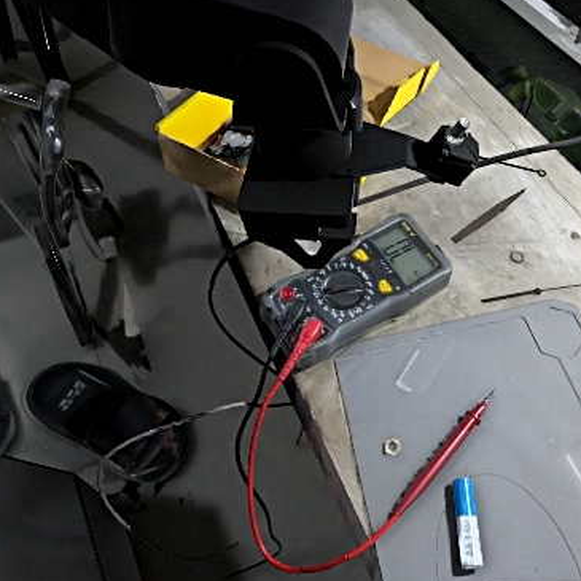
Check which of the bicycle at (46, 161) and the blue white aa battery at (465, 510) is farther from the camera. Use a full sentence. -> Between the bicycle at (46, 161) and the blue white aa battery at (465, 510), the greater distance from the camera belongs to the bicycle.
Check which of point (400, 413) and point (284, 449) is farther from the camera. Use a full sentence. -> Between point (400, 413) and point (284, 449), the greater distance from the camera belongs to point (284, 449).
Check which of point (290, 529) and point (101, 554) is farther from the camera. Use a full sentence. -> Between point (290, 529) and point (101, 554), the greater distance from the camera belongs to point (290, 529).
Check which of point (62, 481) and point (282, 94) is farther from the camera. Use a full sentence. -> Between point (62, 481) and point (282, 94), the greater distance from the camera belongs to point (62, 481).
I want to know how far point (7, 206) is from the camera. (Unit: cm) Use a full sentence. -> The distance between the lens and point (7, 206) is 122.6cm.
